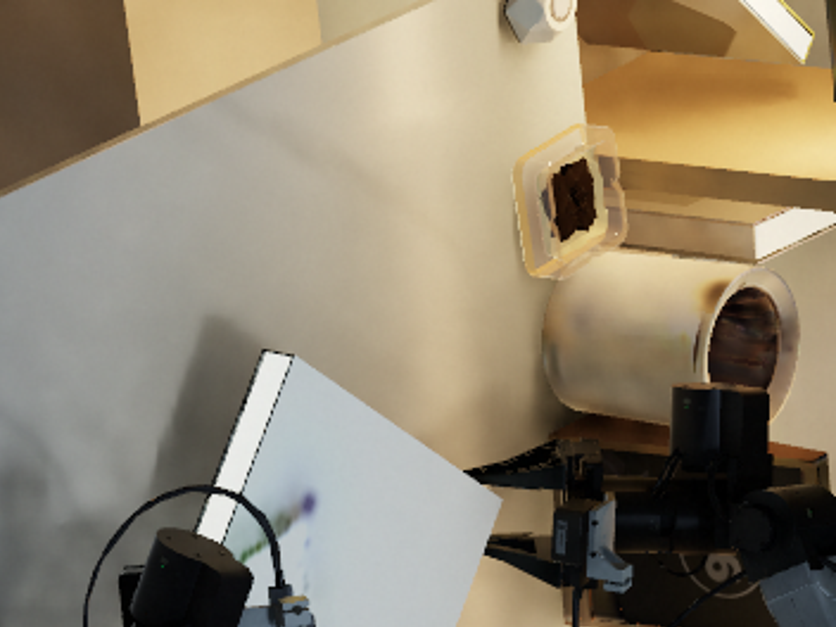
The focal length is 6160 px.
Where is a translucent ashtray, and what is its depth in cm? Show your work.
Pixel: (573, 226)
Endpoints: (560, 133), (579, 268)
Size in the image = sqrt((579 - 560)^2 + (268 - 133)^2) = 136 px
Real size: about 10.6 cm
Depth = focal length * real size / size in the image = 6160 * 10.6 / 136 = 480.1 cm
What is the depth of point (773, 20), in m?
4.846
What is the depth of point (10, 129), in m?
5.245
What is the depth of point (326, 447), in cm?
445.3
